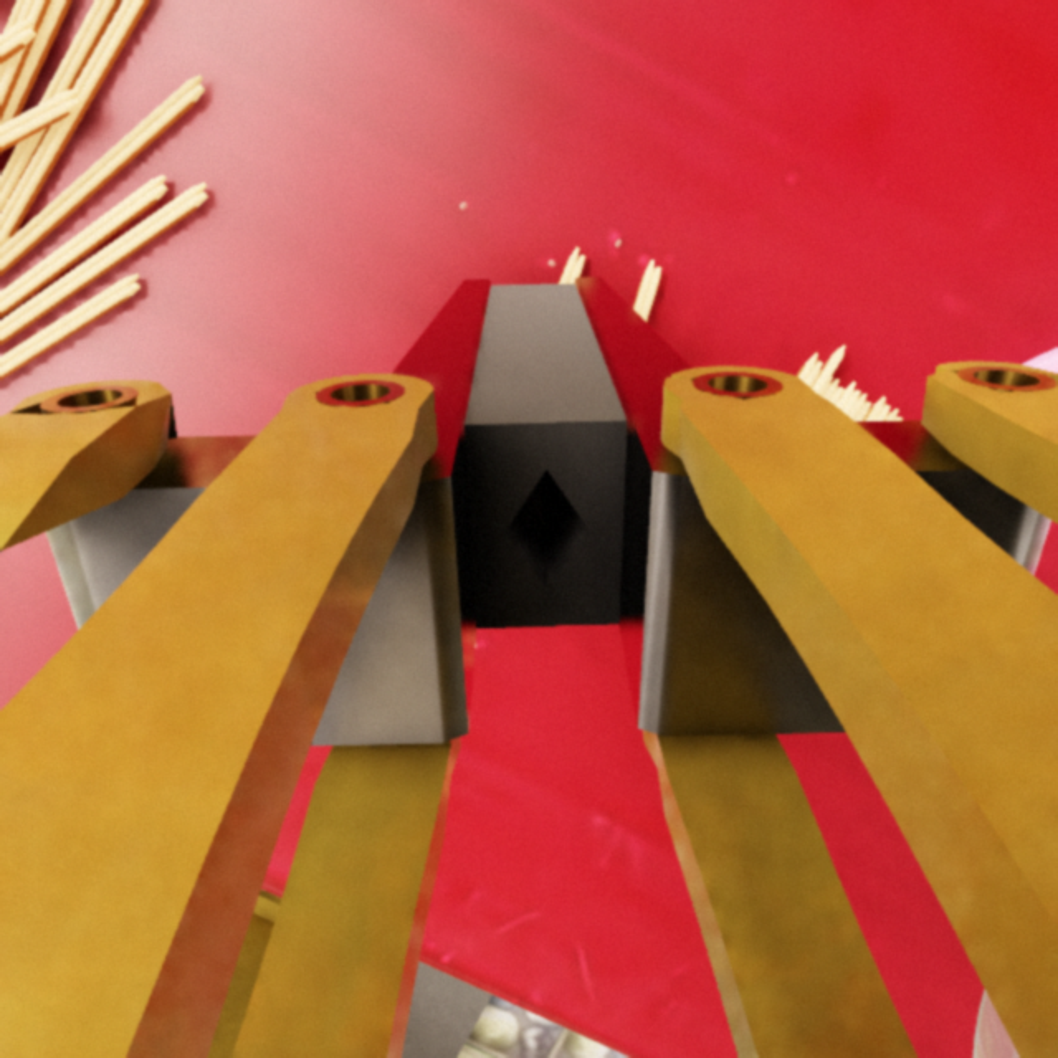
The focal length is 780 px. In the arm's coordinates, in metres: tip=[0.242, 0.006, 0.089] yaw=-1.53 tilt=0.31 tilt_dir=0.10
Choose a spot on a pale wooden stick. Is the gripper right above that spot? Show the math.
Pale wooden stick: at (91, 306)
Where the gripper would land: (534, 352)
Gap right in the image ≈ -0.074 m
Gap up in the image ≈ 0.008 m
Image right, in the arm's axes = (cos(yaw), sin(yaw)) = (cos(-1.53), sin(-1.53)) = (0.041, -0.999)
Image up, in the arm's axes = (-sin(yaw), cos(yaw)) = (0.999, 0.041)
Move = gap right × image right + gap up × image up = -0.074 × (0.041, -0.999) + 0.008 × (0.999, 0.041) = (0.005, 0.074) m
Goal = tip + move = (0.242, 0.006) + (0.005, 0.074) = (0.247, 0.080) m
Distance to move = √(0.005² + 0.074²) = 0.074 m
Lined up (within 0.02 m)? 0.074 ≥ 0.02, so no
